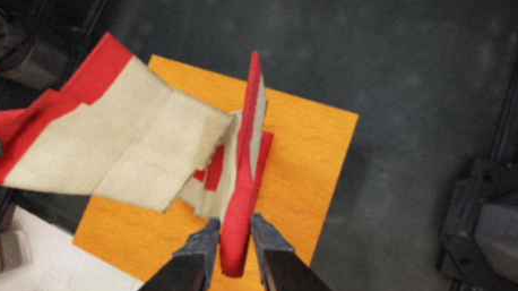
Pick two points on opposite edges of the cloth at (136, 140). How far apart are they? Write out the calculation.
Real size: about 28.3 cm
Endpoints: (0, 110), (264, 169)
Apparent size = sqrt((264 - 0)^2 + (169 - 110)^2) = 271 px
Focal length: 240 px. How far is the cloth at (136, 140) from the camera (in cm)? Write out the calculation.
Distance = focal length * real size / apparent size = 240 * 28.3 / 271 = 25.1 cm
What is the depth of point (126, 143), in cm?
21.6
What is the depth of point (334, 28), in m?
0.472
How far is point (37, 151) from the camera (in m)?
0.168
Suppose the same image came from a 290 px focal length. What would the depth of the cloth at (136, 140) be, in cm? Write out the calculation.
Distance = focal length * real size / apparent size = 290 * 28.3 / 271 = 30.3 cm
